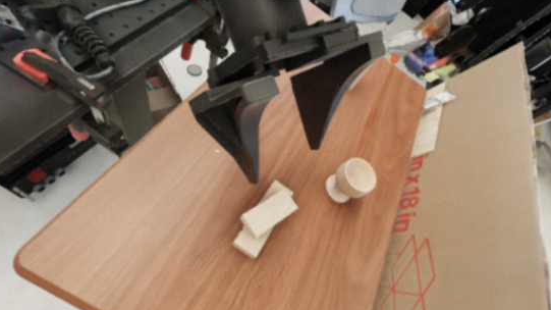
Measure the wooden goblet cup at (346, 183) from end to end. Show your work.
Actual size ~ 6.9 cm
Opposite edges: (329, 195), (371, 167)
Size in pixels = sqrt((371 - 329)**2 + (195 - 167)**2) = 50 px
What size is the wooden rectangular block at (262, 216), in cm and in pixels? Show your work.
Actual size ~ 6.1 cm
Opposite edges: (246, 228), (291, 197)
Size in pixels = sqrt((291 - 246)**2 + (228 - 197)**2) = 55 px
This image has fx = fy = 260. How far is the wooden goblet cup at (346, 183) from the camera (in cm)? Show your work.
Distance = focal length * actual size / size in pixels = 260 * 6.9 / 50 = 35.9 cm
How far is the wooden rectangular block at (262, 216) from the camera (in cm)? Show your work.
Distance = focal length * actual size / size in pixels = 260 * 6.1 / 55 = 28.8 cm
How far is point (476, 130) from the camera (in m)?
0.417
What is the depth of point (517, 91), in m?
0.406
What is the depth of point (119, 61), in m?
0.367
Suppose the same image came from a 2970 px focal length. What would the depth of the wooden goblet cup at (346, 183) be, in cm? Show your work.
Distance = focal length * actual size / size in pixels = 2970 * 6.9 / 50 = 409.9 cm
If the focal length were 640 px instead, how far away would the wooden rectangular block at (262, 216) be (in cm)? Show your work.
Distance = focal length * actual size / size in pixels = 640 * 6.1 / 55 = 71.0 cm
